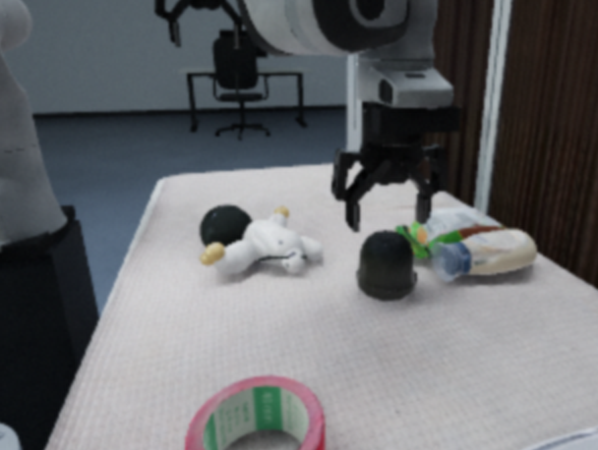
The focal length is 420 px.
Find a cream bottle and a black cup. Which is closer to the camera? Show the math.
Cream bottle: at (513, 251), depth ≈ 58.9 cm
Black cup: at (379, 251), depth ≈ 53.1 cm
Depths: 53.1 < 58.9
Closer to the camera: black cup
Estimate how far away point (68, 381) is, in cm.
73.2
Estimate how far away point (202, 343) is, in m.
0.464
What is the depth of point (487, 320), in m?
0.507
